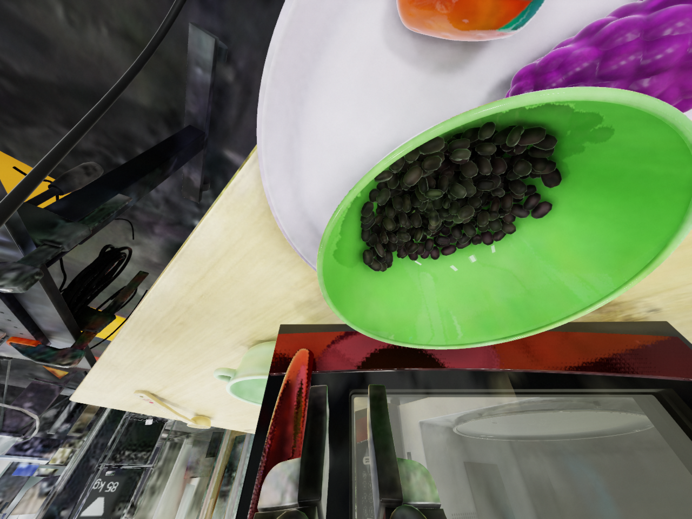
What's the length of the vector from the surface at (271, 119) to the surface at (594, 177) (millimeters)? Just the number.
161

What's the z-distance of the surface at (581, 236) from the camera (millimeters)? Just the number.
130

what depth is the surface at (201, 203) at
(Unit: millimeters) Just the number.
1127

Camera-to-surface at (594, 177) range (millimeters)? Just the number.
109

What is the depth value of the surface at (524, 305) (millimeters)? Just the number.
158

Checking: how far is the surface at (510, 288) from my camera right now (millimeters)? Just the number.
166

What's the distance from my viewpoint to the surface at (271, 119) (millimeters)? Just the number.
120

